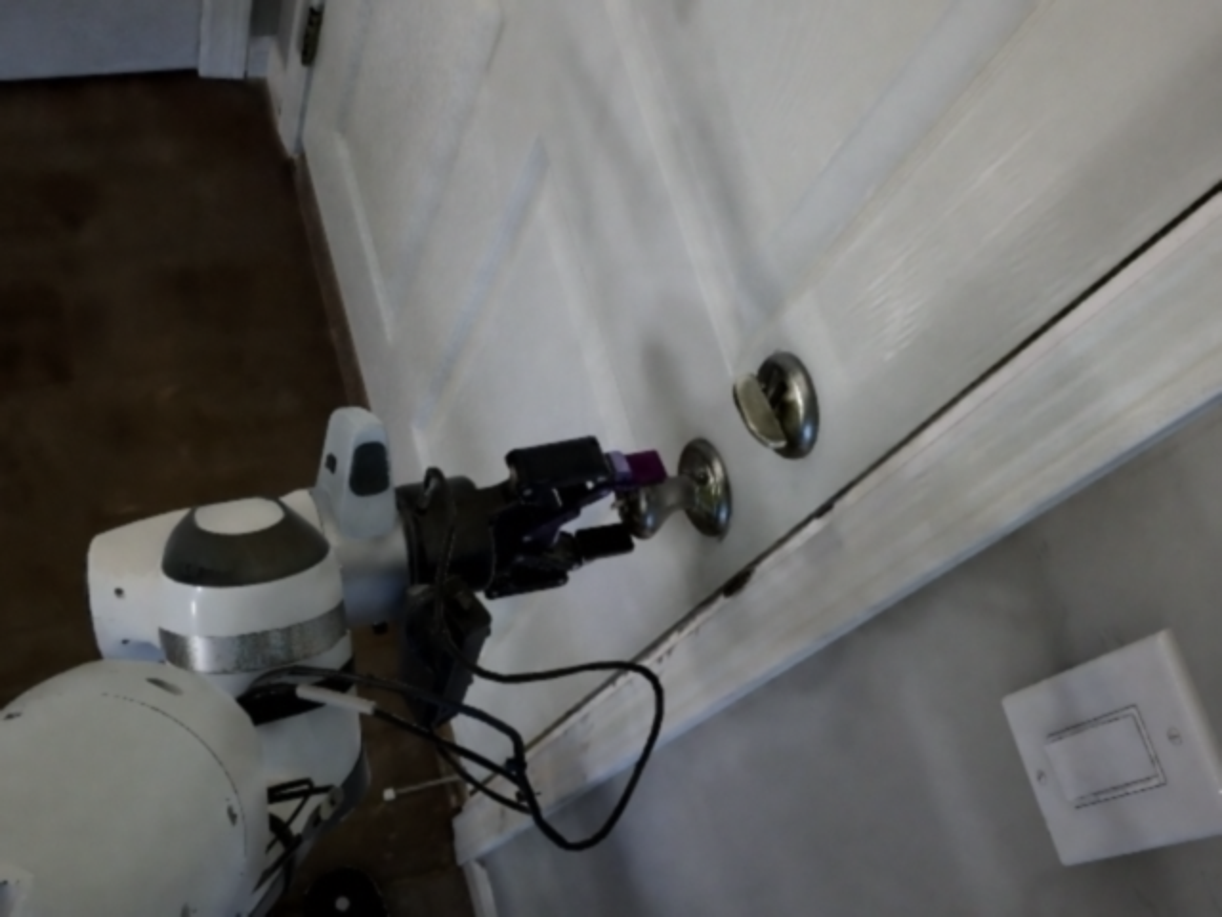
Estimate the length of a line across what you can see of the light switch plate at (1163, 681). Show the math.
True size ~ 7.9 cm
Edges: (1083, 663), (1156, 846)
Size in pixels = sqrt((1156 - 1083)**2 + (846 - 663)**2) = 197 px
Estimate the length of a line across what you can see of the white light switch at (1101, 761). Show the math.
True size ~ 2.6 cm
Edges: (1090, 728), (1111, 788)
Size in pixels = sqrt((1111 - 1090)**2 + (788 - 728)**2) = 64 px
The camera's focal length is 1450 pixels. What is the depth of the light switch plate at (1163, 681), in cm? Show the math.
Depth = focal length * true size / size in pixels = 1450 * 7.9 / 197 = 58.1 cm
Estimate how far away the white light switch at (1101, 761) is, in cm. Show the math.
Depth = focal length * true size / size in pixels = 1450 * 2.6 / 64 = 58.9 cm
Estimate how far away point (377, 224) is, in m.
1.685
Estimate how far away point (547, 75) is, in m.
1.116
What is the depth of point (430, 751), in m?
1.796
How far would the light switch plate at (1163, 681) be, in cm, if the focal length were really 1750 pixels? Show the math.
Depth = focal length * true size / size in pixels = 1750 * 7.9 / 197 = 70.2 cm
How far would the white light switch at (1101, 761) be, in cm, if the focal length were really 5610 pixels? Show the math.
Depth = focal length * true size / size in pixels = 5610 * 2.6 / 64 = 227.9 cm
